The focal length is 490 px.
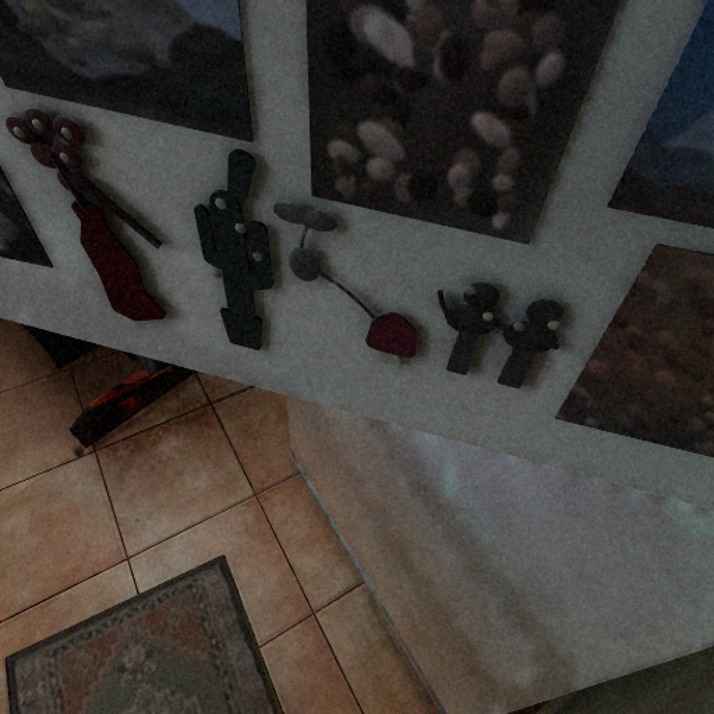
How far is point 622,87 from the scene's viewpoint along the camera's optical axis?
132mm

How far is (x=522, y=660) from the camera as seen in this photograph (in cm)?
63.0

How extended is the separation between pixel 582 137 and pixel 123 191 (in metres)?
0.176

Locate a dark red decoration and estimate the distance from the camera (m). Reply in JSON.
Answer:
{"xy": [119, 262], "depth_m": 0.235}

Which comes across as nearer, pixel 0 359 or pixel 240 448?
pixel 240 448

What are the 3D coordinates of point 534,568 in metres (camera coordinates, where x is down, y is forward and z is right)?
(0.223, 0.522, 0.188)

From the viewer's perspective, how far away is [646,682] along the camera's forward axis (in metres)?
0.843

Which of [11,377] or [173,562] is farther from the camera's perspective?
[11,377]

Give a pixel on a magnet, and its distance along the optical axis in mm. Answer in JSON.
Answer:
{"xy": [469, 327], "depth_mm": 205}

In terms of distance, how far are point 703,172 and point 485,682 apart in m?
0.849

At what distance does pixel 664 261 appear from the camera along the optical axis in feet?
0.537

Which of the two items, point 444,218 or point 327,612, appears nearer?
point 444,218

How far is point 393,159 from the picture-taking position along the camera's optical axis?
0.163m

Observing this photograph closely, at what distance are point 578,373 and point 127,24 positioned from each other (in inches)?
8.22

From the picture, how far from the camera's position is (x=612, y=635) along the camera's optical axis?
449 millimetres

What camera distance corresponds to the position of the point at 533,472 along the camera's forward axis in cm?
46.1

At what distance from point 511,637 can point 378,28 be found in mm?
699

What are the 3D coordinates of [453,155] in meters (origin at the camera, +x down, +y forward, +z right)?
(-0.064, 0.157, 0.031)

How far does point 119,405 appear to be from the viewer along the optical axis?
1436 mm
